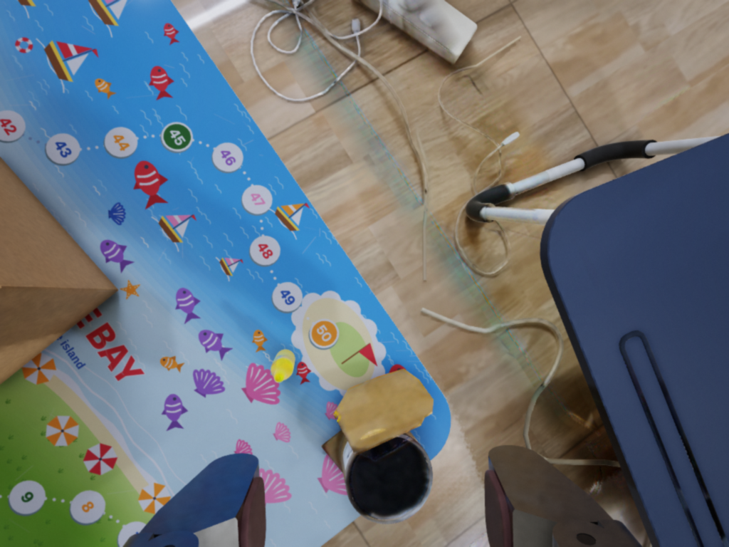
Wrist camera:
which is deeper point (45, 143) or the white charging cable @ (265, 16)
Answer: The white charging cable @ (265, 16)
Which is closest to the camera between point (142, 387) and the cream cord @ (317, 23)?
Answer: Point (142, 387)
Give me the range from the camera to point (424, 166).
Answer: 23.5 in
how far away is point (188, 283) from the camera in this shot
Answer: 10.8 in
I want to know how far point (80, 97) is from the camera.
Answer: 10.7 in
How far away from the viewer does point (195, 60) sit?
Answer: 11.1 in
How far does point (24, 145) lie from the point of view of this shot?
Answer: 10.4 in
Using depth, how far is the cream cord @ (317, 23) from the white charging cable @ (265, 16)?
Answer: 2.9 in
